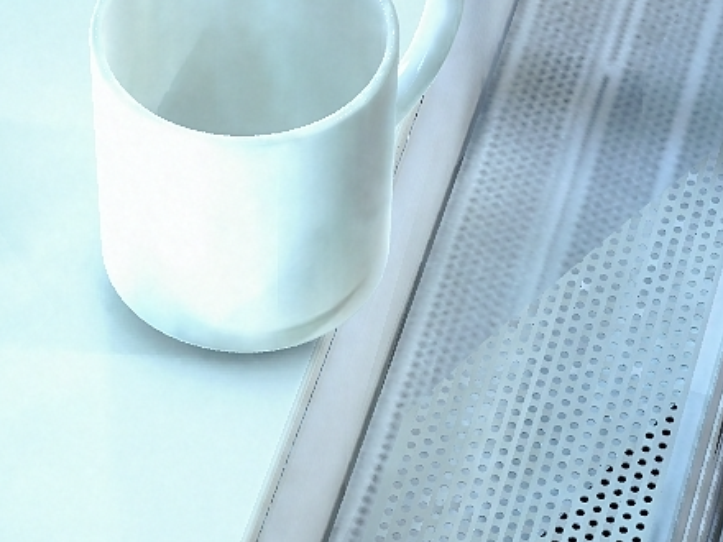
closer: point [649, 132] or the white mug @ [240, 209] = white mug @ [240, 209]
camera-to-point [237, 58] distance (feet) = 3.5
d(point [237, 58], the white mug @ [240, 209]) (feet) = 0.3
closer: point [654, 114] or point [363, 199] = point [363, 199]
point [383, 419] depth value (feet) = 4.1
